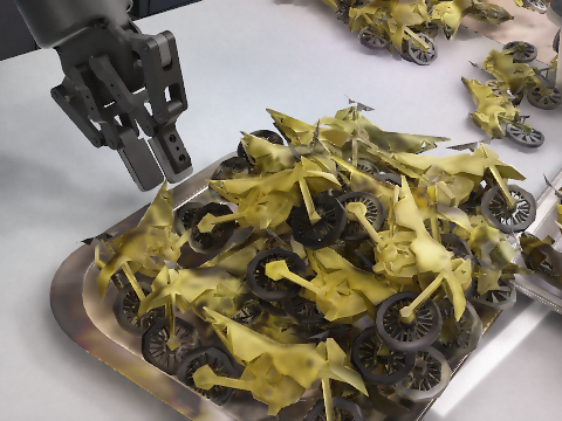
Query: What is the depth value of pixel [319, 398]?
a) 0.50 metres
b) 1.47 metres
c) 0.86 metres
d) 0.29 metres
Result: a) 0.50 metres
Query: Need the closer of pixel [406, 278] and pixel [498, 340] to the camera.
a) pixel [406, 278]
b) pixel [498, 340]
Result: a) pixel [406, 278]
Query: Find out if pixel [259, 406] is farther than 0.3 metres from the camera
a) Yes
b) No
Result: a) Yes
Query: Work out how far pixel [445, 331] is from the camera's viewpoint.
a) 0.23 metres
b) 0.11 metres
c) 0.49 metres
d) 1.06 metres
Result: c) 0.49 metres
Query: Need depth of pixel [374, 66] from the camera.
a) 0.48 metres
b) 0.86 metres
c) 0.15 metres
d) 0.27 metres
Result: b) 0.86 metres
